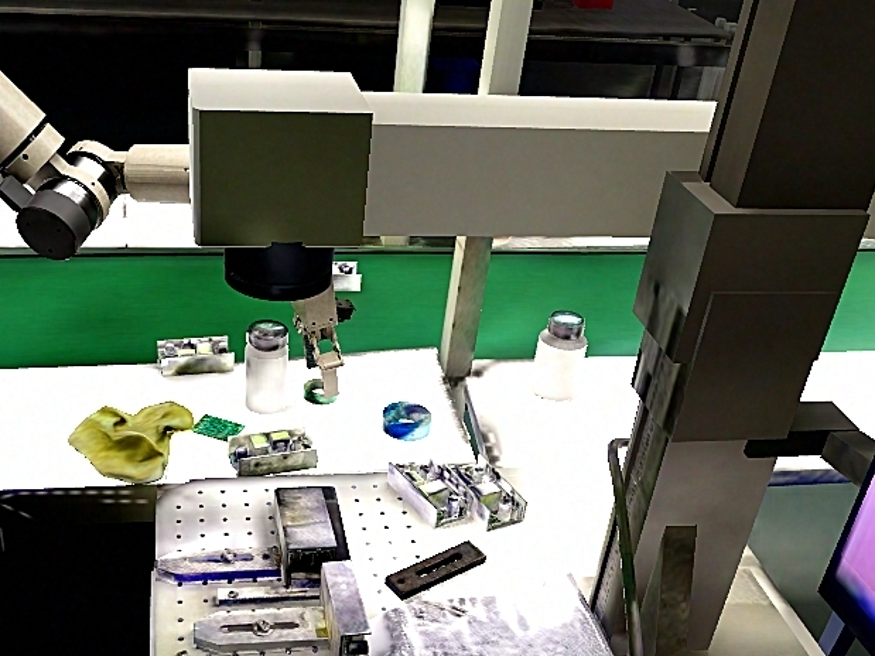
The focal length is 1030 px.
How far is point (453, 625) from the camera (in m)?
1.027
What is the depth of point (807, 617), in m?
2.213
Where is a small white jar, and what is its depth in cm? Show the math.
Pixel: (560, 361)
Endpoints: (534, 362), (580, 370)
Size in the image = √((580 - 534)² + (370 - 362)²) = 47 px
True size ≈ 6.4 cm
Distance from the camera = focal length × true size / size in the image = 1030 × 6.4 / 47 = 140.3 cm
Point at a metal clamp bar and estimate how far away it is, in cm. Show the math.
Pixel: (184, 569)
Endpoints: (154, 568), (279, 561)
Size in the image = √((279 - 154)² + (568 - 561)²) = 125 px
True size ≈ 12.9 cm
Distance from the camera = focal length × true size / size in the image = 1030 × 12.9 / 125 = 106.3 cm
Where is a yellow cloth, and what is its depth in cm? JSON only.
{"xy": [129, 455], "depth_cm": 125.6}
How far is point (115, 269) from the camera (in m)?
1.715
